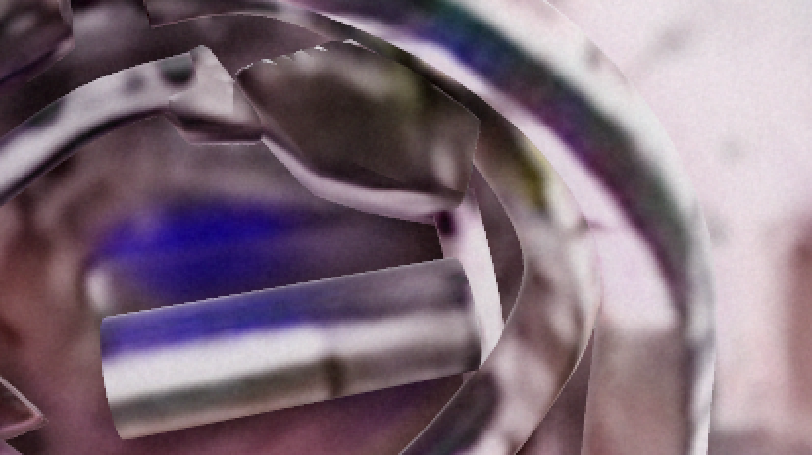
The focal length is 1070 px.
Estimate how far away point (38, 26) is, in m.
0.231
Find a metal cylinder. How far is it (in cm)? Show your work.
Location: (440, 322)
Edge pixels: (104, 380), (474, 307)
Size in pixels = √((474 - 104)² + (380 - 307)²) = 377 px
Actual size ≈ 7.4 cm
Depth = focal length × actual size / size in pixels = 1070 × 7.4 / 377 = 21.0 cm
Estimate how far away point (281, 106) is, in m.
0.220
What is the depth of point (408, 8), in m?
0.205
